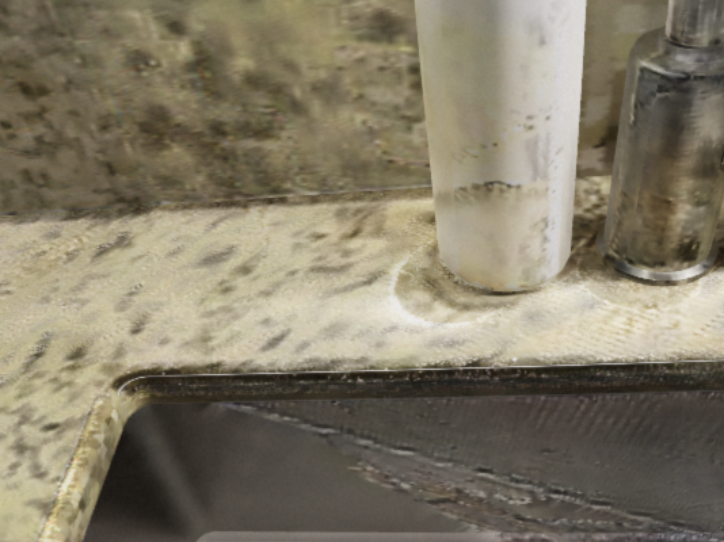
[request] What is the depth value of the spot at <636, 159>? (in cm)
[reply] 32 cm
[request] What is the distance between the camera and the spot at <684, 198>? (in cm)
[reply] 32 cm
[request] camera to the soap dispenser bottle located at <490, 12> distance pls
(in cm)
[reply] 26 cm
[request] Tell me the distance from the viewpoint to the spot at <650, 75>. (in cm)
[reply] 29 cm
